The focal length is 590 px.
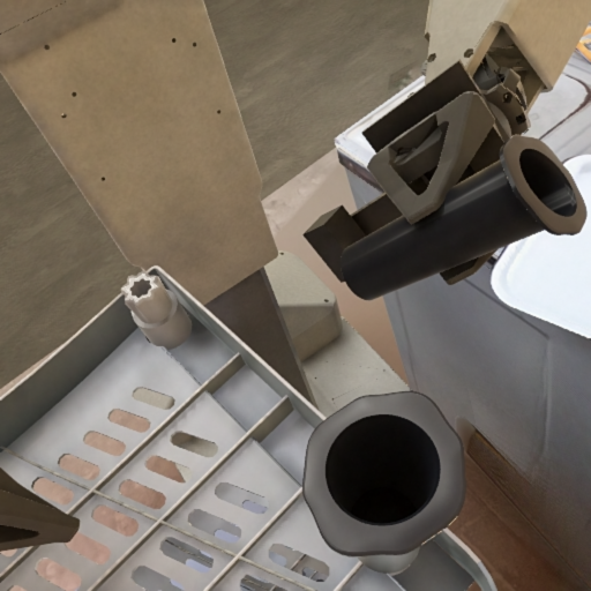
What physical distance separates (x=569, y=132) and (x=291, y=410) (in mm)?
604

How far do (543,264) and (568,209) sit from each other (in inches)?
16.10

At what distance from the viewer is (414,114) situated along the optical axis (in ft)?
1.081

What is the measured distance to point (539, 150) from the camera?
9.76 inches

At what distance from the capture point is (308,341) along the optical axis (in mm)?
1310

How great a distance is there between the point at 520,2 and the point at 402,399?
32.8 cm

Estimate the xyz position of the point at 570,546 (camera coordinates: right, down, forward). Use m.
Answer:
(0.534, 0.487, 1.146)

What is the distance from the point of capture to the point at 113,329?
1.159 feet

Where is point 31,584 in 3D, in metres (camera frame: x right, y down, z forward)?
(-0.129, 0.141, 0.288)

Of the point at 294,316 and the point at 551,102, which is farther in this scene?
the point at 294,316

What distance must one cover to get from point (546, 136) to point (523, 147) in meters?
0.563

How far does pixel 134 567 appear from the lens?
0.279m

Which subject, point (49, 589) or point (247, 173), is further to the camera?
point (247, 173)

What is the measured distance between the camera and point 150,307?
328 mm

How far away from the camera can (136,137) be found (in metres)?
0.574

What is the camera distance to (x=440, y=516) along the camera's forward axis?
0.155 m

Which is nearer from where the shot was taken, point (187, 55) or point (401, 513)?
point (401, 513)

